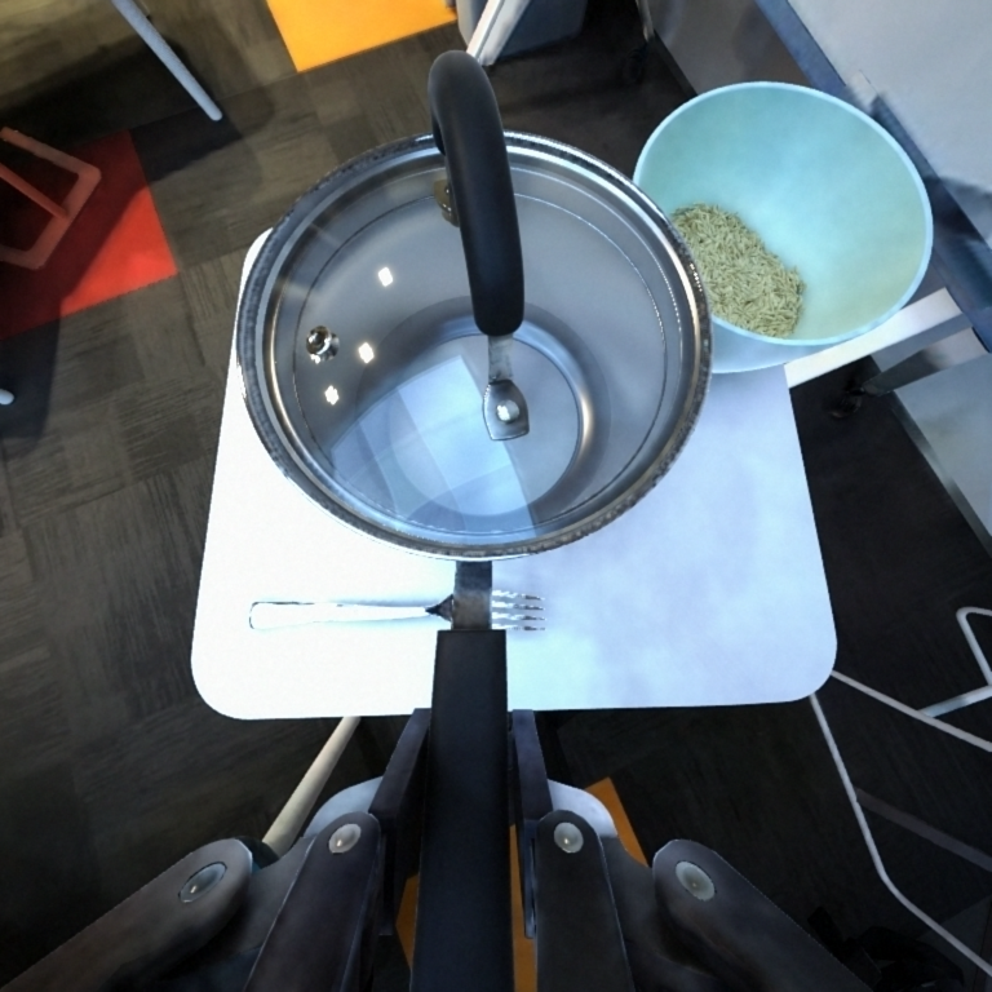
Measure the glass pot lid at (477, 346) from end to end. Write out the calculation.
True size ≈ 16.6 cm
Endpoints: (319, 204), (636, 490)
Size in the image = √((636 - 319)² + (490 - 204)²) = 427 px
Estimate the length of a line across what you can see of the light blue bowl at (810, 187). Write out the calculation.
True size ≈ 14.9 cm
Endpoints: (737, 84), (844, 342)
Size in the image = √((844 - 737)² + (342 - 84)²) = 279 px
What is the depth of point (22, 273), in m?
0.918
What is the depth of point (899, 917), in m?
0.701
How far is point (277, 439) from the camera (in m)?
0.105
